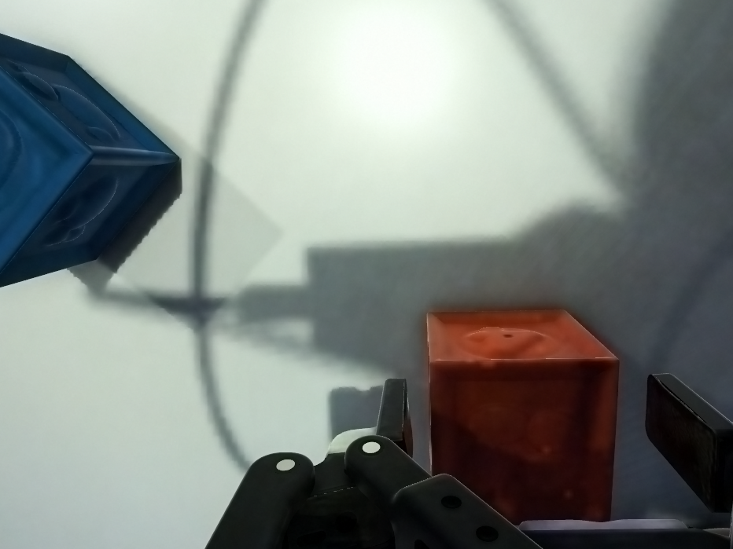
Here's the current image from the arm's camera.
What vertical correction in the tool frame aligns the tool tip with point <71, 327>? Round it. 1 cm up
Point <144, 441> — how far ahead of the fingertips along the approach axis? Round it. 3 cm
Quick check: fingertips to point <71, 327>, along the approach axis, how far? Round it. 3 cm
